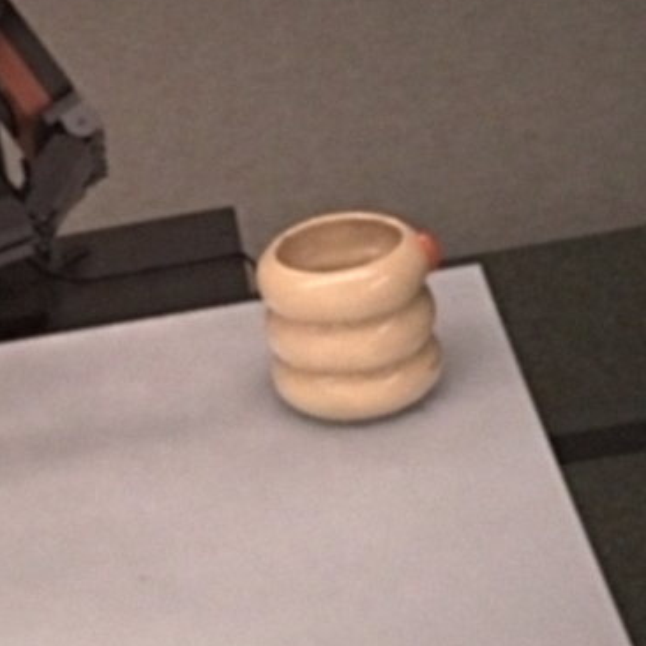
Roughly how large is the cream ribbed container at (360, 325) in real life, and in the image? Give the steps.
Actual size: about 10.3 cm
Edges: (265, 320), (435, 312)
Size in pixels = sqrt((435 - 265)^2 + (320 - 312)^2) = 170 px
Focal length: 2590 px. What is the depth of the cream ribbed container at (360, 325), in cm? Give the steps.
Distance from the camera = focal length * actual size / size in pixels = 2590 * 10.3 / 170 = 156.9 cm
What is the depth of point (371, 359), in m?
1.549
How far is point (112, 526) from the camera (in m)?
1.515
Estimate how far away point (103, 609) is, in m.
1.431
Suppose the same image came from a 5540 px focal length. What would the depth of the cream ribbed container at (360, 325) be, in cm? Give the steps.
Distance from the camera = focal length * actual size / size in pixels = 5540 * 10.3 / 170 = 335.7 cm
